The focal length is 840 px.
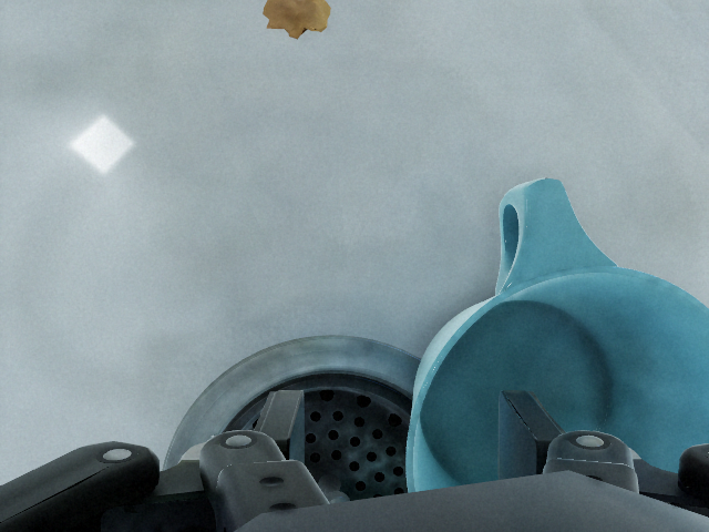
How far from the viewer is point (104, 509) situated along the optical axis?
11.9 cm

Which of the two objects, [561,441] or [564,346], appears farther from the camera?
[564,346]

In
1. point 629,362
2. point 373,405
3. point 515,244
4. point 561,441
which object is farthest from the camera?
point 373,405

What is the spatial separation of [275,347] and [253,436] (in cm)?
13.2

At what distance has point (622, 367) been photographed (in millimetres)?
268

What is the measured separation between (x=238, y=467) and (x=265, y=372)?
0.158m

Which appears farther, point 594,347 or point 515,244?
point 594,347

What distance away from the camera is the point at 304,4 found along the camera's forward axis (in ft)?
0.829

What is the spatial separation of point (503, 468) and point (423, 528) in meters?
0.137

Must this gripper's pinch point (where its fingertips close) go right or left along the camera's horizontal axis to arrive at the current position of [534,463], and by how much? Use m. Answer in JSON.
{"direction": "right", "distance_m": 0.021}

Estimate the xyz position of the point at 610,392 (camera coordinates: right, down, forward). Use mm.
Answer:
(85, 42, 276)

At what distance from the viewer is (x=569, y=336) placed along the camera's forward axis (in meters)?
0.274

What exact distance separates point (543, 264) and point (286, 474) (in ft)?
0.390

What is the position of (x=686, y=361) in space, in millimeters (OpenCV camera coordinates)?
(95, 27, 239)

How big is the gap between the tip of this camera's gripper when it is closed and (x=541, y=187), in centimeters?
7.2

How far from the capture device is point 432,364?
0.682 ft

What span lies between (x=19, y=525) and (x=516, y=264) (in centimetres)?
13.8

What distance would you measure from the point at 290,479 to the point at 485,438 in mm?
177

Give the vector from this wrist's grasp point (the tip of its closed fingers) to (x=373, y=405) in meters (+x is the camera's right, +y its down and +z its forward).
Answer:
(-0.003, 0.012, 0.111)

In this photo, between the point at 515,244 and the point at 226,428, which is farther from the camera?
the point at 226,428

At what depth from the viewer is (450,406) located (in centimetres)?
27.1

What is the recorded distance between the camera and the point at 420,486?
224 mm

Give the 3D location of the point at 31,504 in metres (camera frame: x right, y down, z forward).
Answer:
(-0.042, 0.031, 0.109)

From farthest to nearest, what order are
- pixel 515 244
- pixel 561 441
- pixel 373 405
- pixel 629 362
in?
pixel 373 405 > pixel 629 362 > pixel 515 244 > pixel 561 441

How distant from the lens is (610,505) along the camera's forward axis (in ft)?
0.141

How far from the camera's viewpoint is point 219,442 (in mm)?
134

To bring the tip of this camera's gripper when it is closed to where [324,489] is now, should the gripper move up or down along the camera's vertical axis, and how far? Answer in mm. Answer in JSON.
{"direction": "down", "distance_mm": 41}
